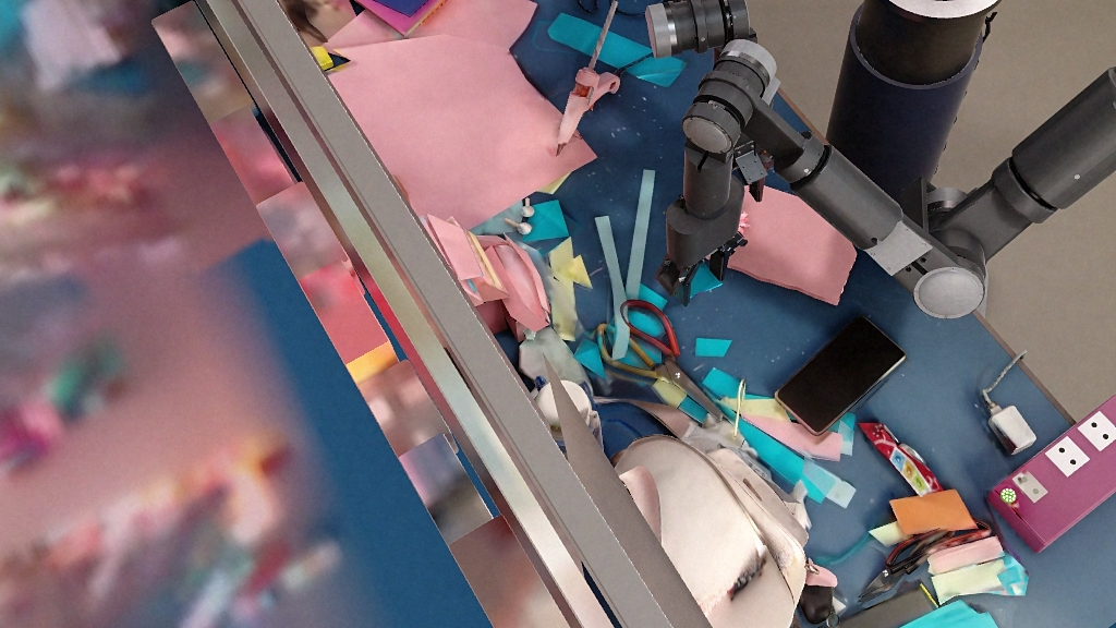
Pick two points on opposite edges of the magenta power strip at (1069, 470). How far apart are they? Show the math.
True size ~ 8.5 cm
Edge pixels: (1049, 444), (1097, 505)
Apparent size = sqrt((1097 - 1049)**2 + (505 - 444)**2) = 78 px
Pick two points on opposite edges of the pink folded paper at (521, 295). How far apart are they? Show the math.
True size ~ 12.1 cm
Edge pixels: (505, 245), (534, 332)
Apparent size = sqrt((534 - 505)**2 + (332 - 245)**2) = 92 px
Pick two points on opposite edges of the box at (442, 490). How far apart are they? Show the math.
True size ~ 6.0 cm
Edge pixels: (422, 502), (468, 476)
Apparent size = sqrt((468 - 422)**2 + (502 - 476)**2) = 53 px
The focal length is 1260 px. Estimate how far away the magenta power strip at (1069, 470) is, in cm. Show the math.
Depth = focal length * true size / apparent size = 1260 * 8.5 / 78 = 137.3 cm
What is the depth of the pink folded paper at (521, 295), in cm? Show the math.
Depth = focal length * true size / apparent size = 1260 * 12.1 / 92 = 165.7 cm
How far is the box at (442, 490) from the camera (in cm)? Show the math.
Depth = focal length * true size / apparent size = 1260 * 6.0 / 53 = 142.6 cm
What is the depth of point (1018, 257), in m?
2.438
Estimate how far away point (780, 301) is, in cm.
162.0
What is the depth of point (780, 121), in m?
1.218
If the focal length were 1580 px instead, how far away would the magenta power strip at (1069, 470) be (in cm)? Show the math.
Depth = focal length * true size / apparent size = 1580 * 8.5 / 78 = 172.2 cm
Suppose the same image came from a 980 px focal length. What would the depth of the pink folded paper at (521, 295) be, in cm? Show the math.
Depth = focal length * true size / apparent size = 980 * 12.1 / 92 = 128.9 cm
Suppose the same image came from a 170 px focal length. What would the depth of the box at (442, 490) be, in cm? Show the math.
Depth = focal length * true size / apparent size = 170 * 6.0 / 53 = 19.2 cm
